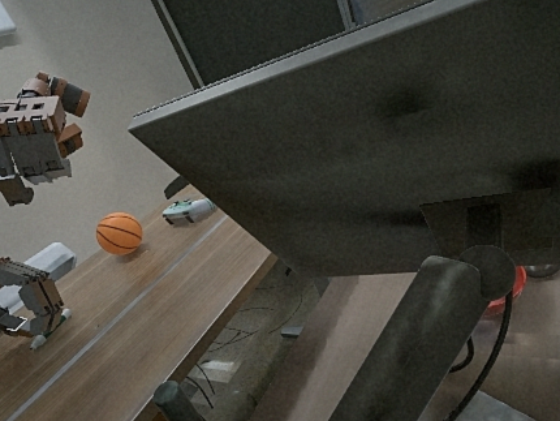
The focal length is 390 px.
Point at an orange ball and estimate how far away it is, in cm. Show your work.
Position in the image: (117, 239)
Opposite edges: (119, 212), (119, 255)
Size in pixels = 255 - 212 = 43 px
Physical size: about 11.5 cm
Distance = focal length * physical size / size in pixels = 390 * 11.5 / 43 = 104.3 cm
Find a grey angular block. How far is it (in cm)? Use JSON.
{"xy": [486, 420], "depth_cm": 49.0}
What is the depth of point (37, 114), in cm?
67.7
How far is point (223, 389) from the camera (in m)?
1.802
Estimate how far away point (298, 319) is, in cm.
203.1
